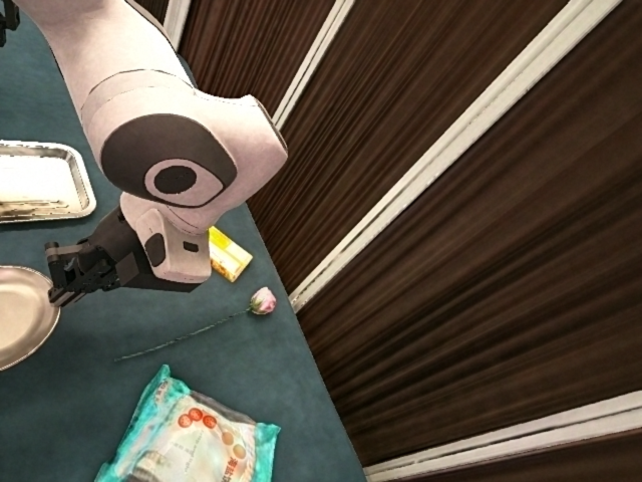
Prompt: Need depth of the point at (490,295) from the camera.
Response: about 54.7 centimetres

Prompt: How far from the camera would you say the pink rose at (264,299) is?
Response: about 64.5 centimetres

Prompt: Tell me how far it is between the point at (353,475) and the pink rose at (264,299).
Response: about 34.3 centimetres

Prompt: Please determine how far apart the point at (105,28) and the point at (288,469) are.
Response: about 60.5 centimetres

